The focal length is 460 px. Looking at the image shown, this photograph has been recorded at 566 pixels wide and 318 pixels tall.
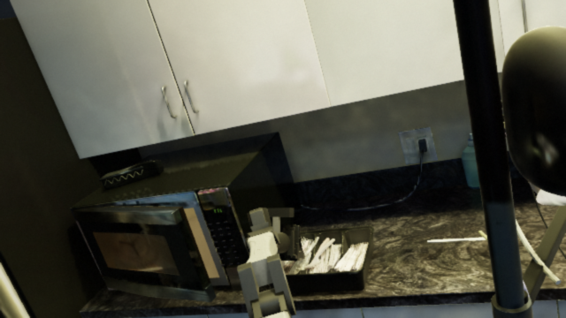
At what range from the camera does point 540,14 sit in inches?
43.81

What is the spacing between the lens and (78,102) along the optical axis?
1594 mm

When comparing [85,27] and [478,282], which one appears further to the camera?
[85,27]

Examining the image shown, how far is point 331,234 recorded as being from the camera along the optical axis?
1.48m

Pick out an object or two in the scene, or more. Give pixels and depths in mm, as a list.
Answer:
- cabinet door [105,44]: 1478 mm

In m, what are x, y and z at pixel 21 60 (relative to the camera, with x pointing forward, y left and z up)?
(1.525, 0.861, 0.325)

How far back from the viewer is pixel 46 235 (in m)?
1.51

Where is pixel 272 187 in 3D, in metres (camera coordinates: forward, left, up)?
(1.581, 0.035, -0.098)

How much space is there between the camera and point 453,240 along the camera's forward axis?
135.2 cm

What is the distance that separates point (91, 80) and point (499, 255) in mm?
1393

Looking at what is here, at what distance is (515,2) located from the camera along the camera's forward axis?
1118 mm

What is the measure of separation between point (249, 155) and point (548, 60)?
114.1 centimetres

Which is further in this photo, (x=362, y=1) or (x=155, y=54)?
(x=155, y=54)

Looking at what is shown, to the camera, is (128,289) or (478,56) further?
(128,289)

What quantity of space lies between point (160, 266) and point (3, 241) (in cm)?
47.0

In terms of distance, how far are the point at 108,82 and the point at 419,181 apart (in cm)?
114.5

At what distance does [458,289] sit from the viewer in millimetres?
1156

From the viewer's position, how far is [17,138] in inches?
57.65
